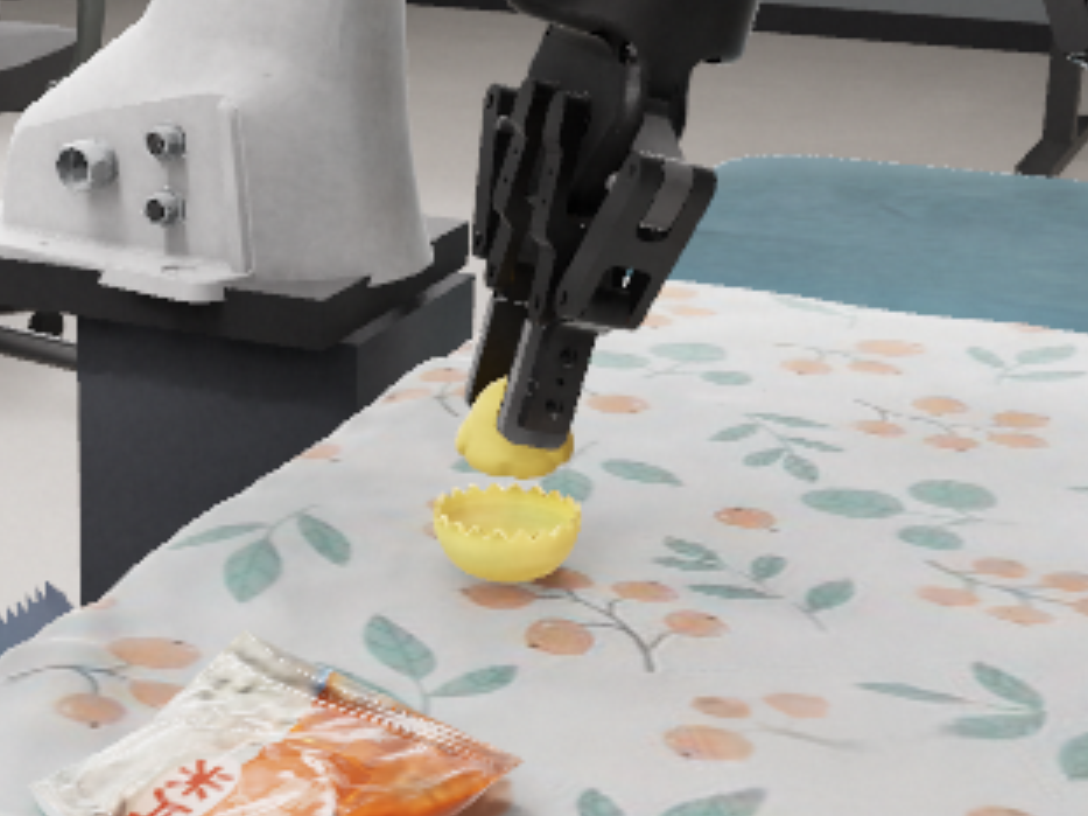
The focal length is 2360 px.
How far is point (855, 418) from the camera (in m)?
0.921
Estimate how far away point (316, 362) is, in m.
1.027
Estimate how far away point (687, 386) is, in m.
0.955
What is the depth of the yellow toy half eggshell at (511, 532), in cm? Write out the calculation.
Physical size ≈ 4.6 cm
Edge pixels: (433, 532), (579, 532)
Apparent size = 579 - 433 = 146 px
Depth = focal length × physical size / apparent size = 2360 × 4.6 / 146 = 74.4 cm
